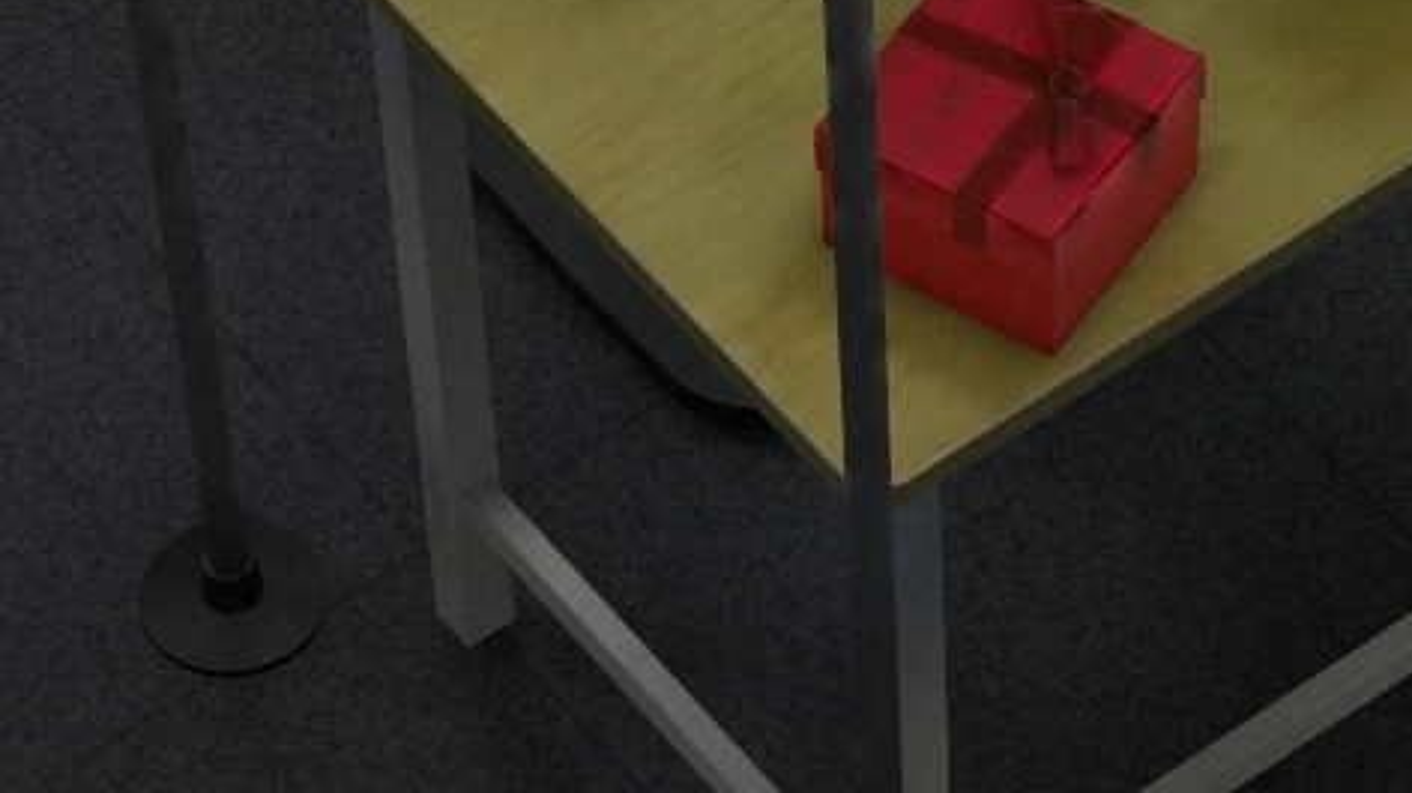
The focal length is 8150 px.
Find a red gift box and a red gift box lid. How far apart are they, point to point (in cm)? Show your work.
Red gift box: pixel (916, 240), depth ≈ 436.0 cm
Red gift box lid: pixel (997, 139), depth ≈ 433.1 cm
Gap across the image ≈ 7.0 cm
Depth gap = 436.0 - 433.1 = 2.9 cm
Total distance = √(gap across the image² + depth gap²) = √(7.0² + 2.9²) = 7.6 cm
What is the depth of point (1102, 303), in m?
4.39
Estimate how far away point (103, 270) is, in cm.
533.8
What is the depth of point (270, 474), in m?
5.24
